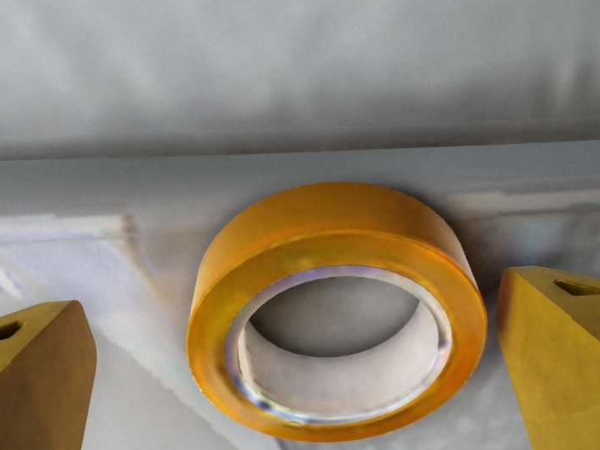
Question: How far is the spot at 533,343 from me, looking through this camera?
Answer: About 8.9 cm

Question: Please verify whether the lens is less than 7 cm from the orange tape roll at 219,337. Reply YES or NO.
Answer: NO

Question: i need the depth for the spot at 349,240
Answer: About 8.3 cm

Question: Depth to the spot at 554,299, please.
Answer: About 8.1 cm

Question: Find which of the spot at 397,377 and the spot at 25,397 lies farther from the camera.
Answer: The spot at 397,377

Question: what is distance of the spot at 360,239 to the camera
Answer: About 8.3 cm

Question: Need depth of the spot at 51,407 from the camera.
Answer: About 8.7 cm

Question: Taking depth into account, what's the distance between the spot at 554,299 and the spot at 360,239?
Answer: About 2.8 cm

